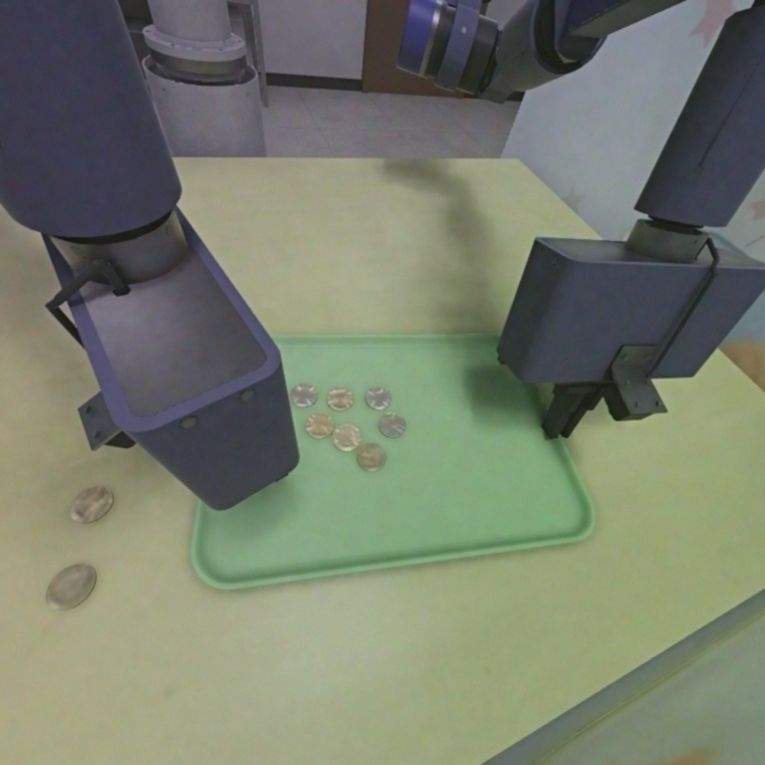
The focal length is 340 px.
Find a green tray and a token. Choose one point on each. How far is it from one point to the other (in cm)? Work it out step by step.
Green tray: at (469, 450), depth ≈ 29.1 cm
Token: at (350, 434), depth ≈ 28.1 cm
Difference across the image ≈ 10.2 cm
Depth difference = 29.1 - 28.1 = 1.0 cm
Distance = √(difference across the image² + depth difference²) = √(10.2² + 1.0²) = 10.2 cm
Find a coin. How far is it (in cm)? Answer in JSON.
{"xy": [82, 513], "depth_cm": 22.4}
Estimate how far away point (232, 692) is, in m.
0.188
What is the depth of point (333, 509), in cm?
24.8
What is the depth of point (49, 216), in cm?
9.0
